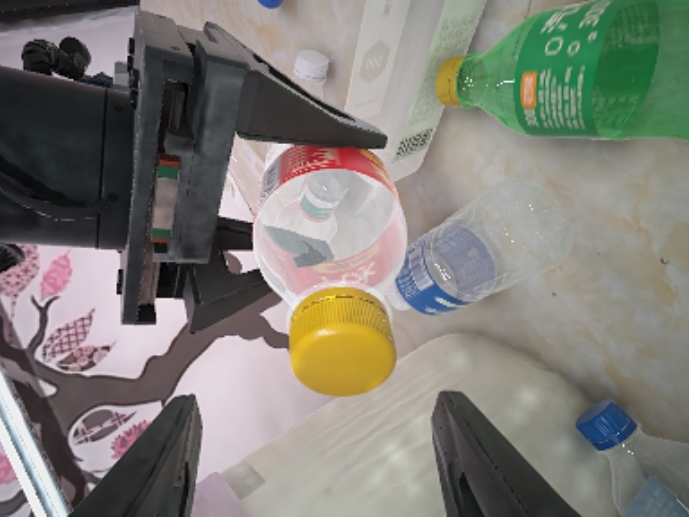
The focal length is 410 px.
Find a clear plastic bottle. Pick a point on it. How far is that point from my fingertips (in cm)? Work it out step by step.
Where the fingertips would meet: pixel (316, 418), depth ≈ 9.7 cm
Clear plastic bottle: pixel (460, 266), depth ≈ 26.9 cm
Ahead = object depth − fingertip depth = 26.9 − 9.7 = 17.2 cm
Right of the fingertips ≈ 10.3 cm
Down from the fingertips ≈ -3.3 cm
Distance = √(ahead² + right² + down²) = √(17.2² + 10.3² + (-3.3)²) = 20.3 cm
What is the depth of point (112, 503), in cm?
6.5
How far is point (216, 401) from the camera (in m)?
0.63
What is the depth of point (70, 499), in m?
0.53
